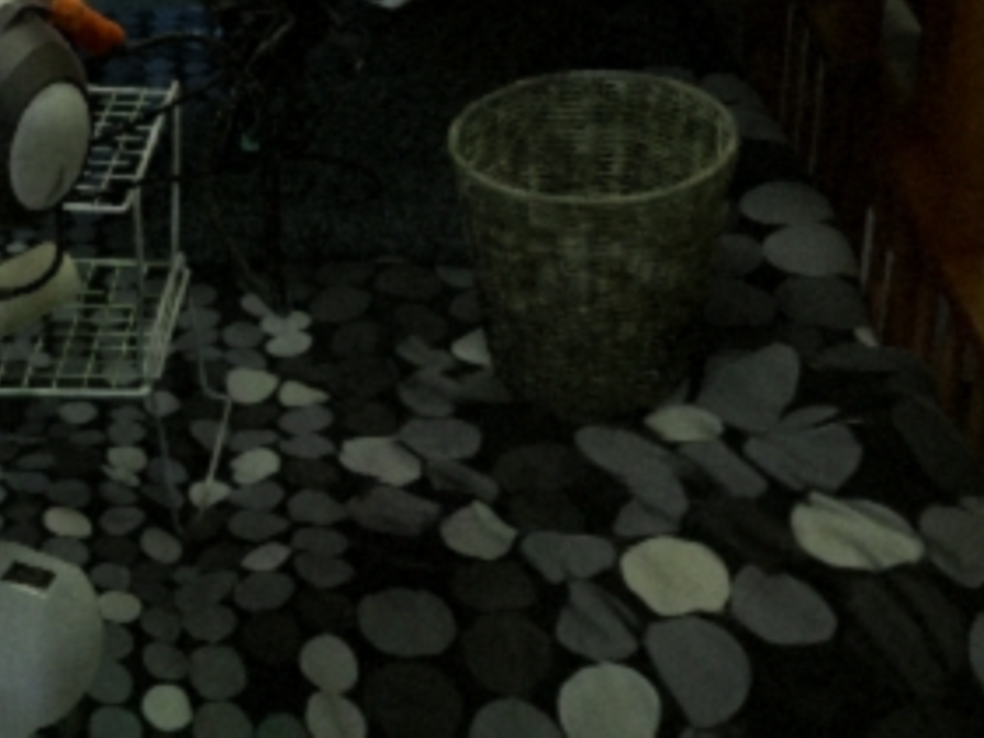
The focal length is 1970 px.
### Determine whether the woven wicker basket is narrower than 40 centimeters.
Yes

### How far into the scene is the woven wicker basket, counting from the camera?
193 centimeters

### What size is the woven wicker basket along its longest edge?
36 centimeters

